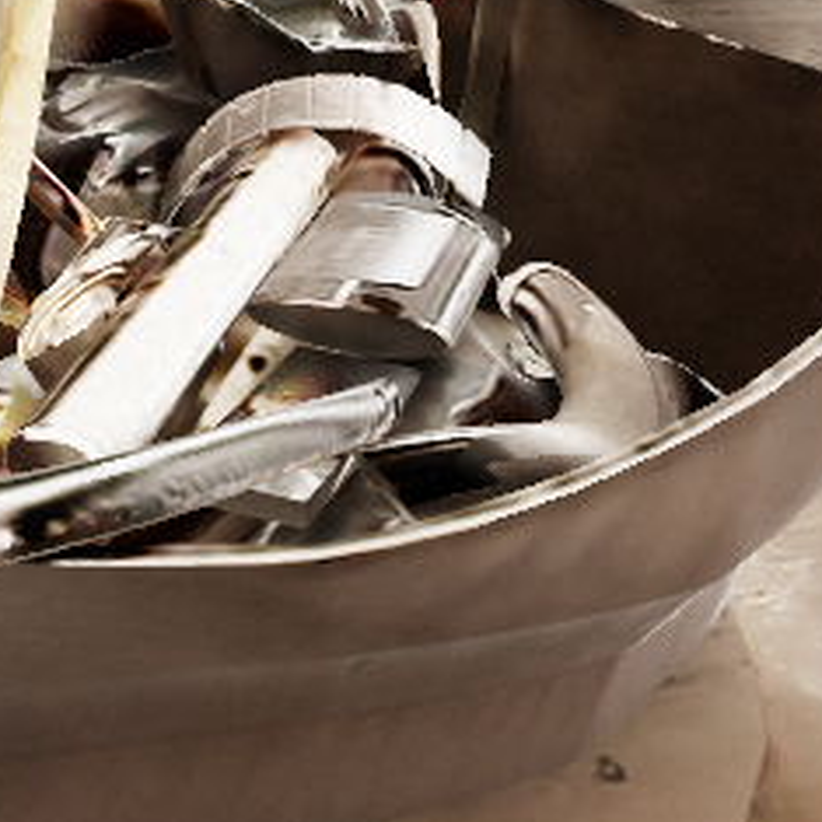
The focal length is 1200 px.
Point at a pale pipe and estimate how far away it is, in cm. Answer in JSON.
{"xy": [194, 316], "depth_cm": 27.6}
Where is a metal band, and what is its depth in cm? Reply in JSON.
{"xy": [243, 124], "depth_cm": 35.2}
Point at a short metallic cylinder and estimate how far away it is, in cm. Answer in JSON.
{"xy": [369, 246], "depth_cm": 31.2}
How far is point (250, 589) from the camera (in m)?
0.20
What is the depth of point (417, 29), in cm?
47.5
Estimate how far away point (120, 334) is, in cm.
26.4
